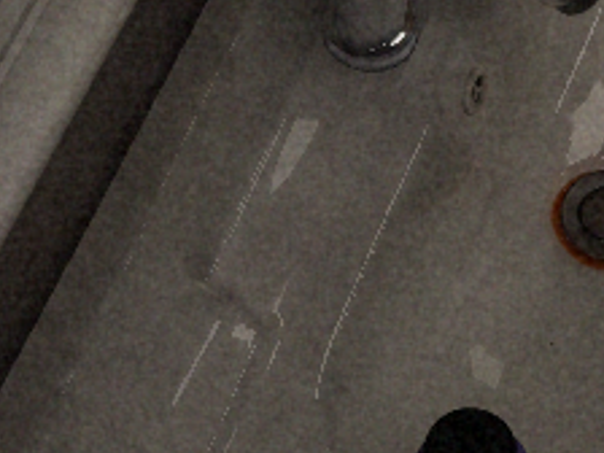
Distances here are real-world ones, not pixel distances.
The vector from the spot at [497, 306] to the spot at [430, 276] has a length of 5 cm.
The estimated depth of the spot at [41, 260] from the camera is 83 cm.
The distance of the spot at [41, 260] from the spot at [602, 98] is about 41 cm.
